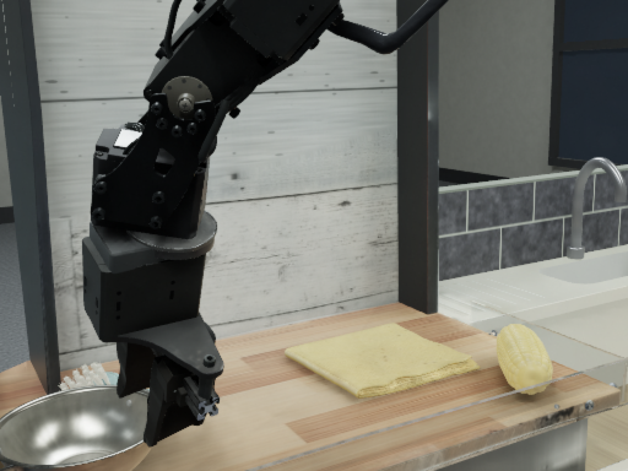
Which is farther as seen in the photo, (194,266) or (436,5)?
(194,266)

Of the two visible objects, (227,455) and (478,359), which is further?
(478,359)

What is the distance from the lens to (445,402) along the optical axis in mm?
496

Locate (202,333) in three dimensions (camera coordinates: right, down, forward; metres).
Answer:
(-0.050, 0.044, 0.330)

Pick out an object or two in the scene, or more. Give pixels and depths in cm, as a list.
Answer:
- yellow corn cob (531, 366): 48.5 cm
- folded yellow cloth (375, 369): 53.7 cm

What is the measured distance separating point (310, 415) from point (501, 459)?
132 millimetres

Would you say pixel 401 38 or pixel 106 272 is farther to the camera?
pixel 106 272

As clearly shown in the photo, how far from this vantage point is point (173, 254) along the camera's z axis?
30.8 centimetres

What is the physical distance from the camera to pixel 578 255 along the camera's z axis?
0.86 meters

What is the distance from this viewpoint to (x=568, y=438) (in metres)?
0.52

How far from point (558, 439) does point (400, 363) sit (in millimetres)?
123

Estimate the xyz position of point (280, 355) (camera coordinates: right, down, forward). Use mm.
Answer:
(-27, 97, 590)

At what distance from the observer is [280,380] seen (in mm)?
540

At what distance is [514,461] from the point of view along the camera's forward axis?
1.633 ft

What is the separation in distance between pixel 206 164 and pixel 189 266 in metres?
0.05

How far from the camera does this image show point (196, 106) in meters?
0.27

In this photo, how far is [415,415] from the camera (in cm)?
47.9

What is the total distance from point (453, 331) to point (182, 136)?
410 millimetres
